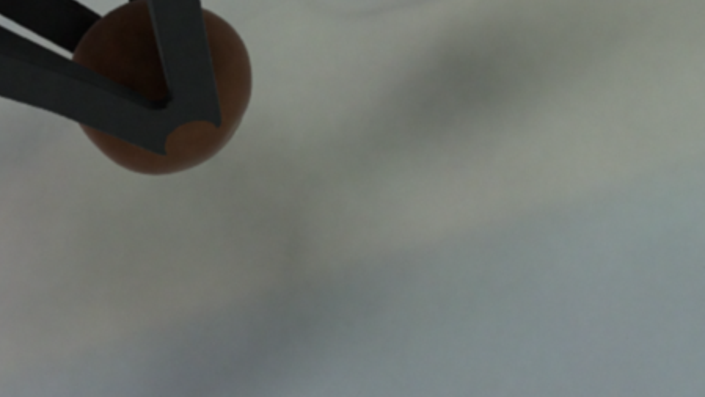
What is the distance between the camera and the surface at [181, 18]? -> I'd estimate 236 millimetres.
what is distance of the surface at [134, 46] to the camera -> 253 millimetres or so.
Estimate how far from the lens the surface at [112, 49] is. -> 255 millimetres from the camera.
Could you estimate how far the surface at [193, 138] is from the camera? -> Estimated at 258 millimetres.
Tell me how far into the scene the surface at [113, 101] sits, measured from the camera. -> The surface at [113, 101] sits about 243 millimetres away.
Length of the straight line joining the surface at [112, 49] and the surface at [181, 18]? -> About 26 millimetres apart.
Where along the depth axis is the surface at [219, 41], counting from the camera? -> Its depth is about 260 millimetres.
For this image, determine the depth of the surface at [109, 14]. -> 264 millimetres, roughly.
